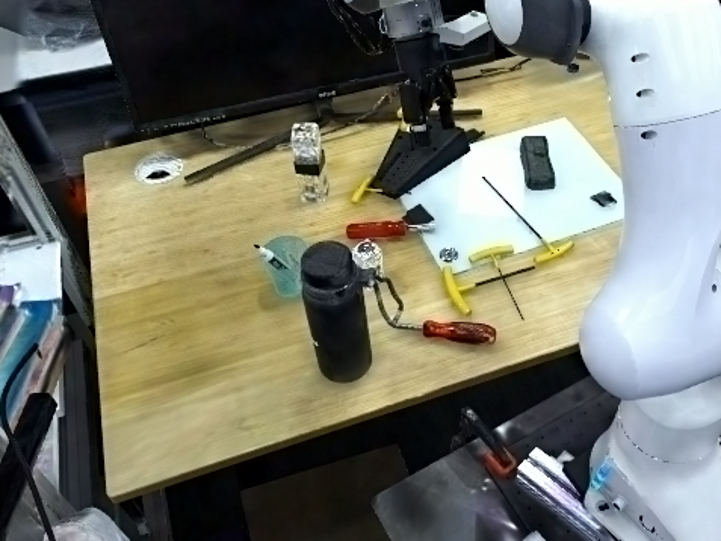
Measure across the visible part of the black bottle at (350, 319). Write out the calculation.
Actual size: about 13.1 cm
Endpoints: (310, 329), (403, 308)
Size in pixels = sqrt((403 - 310)^2 + (329 - 308)^2) = 95 px
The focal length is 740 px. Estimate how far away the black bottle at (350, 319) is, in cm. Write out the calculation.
Depth = focal length * actual size / size in pixels = 740 * 13.1 / 95 = 102.0 cm
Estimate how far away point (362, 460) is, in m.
1.618
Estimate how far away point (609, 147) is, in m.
1.452
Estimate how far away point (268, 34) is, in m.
1.364
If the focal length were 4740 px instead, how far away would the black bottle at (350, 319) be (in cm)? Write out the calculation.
Depth = focal length * actual size / size in pixels = 4740 * 13.1 / 95 = 653.6 cm
